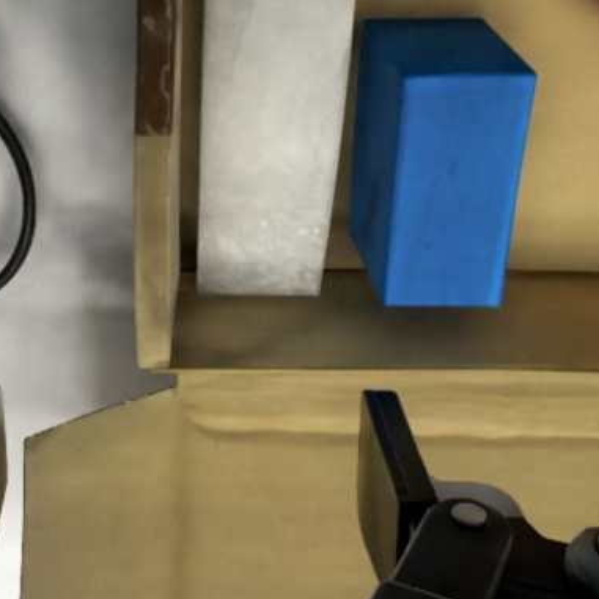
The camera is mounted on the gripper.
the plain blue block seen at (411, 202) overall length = 7 centimeters
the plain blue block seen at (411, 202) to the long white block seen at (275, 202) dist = 4 centimeters
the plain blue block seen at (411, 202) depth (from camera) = 23 centimeters
